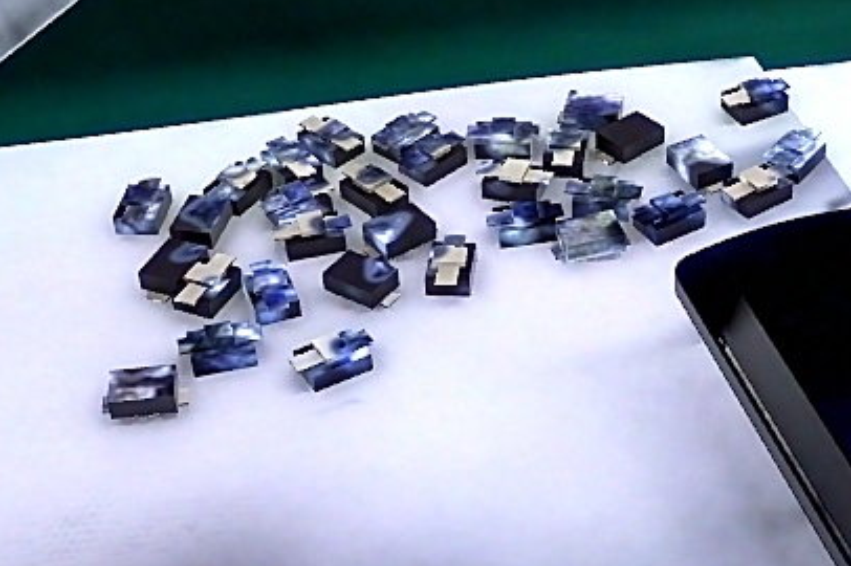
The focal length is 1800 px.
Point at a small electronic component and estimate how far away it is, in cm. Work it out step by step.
Location: (323, 361)
Edge pixels: (297, 373), (375, 342)
Apparent size = √((375 - 297)² + (373 - 342)²) = 84 px
Physical size ≈ 3.4 cm
Distance = focal length × physical size / apparent size = 1800 × 3.4 / 84 = 72.9 cm
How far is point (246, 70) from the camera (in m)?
0.932
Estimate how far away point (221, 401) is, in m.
0.715
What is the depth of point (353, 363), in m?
0.720
